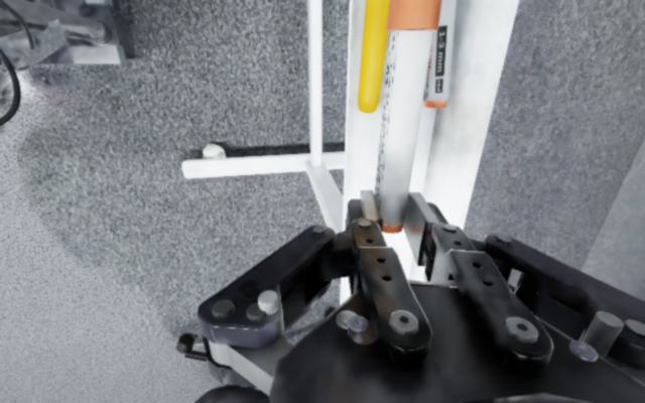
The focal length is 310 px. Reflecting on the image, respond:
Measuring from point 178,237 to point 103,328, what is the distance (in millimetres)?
516

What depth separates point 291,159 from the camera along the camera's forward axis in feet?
2.99

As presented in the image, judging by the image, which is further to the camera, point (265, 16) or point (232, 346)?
point (265, 16)

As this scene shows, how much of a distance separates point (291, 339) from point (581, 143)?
1445mm

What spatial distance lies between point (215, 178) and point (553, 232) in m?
1.47

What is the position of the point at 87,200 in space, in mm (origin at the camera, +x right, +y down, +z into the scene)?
(-736, -2, 961)

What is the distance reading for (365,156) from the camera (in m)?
0.22

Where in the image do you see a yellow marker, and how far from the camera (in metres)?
(373, 64), 0.178 metres

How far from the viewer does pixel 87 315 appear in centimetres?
114.6

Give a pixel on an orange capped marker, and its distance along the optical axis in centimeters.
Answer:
(393, 167), 14.6 centimeters

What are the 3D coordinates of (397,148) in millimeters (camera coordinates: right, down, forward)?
(35, -24, 142)

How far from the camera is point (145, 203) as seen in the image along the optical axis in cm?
99.7

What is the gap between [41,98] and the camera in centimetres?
82.1

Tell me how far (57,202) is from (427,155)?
1148 millimetres

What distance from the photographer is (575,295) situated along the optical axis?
92 mm

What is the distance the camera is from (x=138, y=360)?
1286mm

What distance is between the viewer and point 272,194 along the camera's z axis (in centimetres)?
106.4

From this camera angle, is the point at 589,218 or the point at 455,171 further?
the point at 589,218

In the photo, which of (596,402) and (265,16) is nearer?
(596,402)
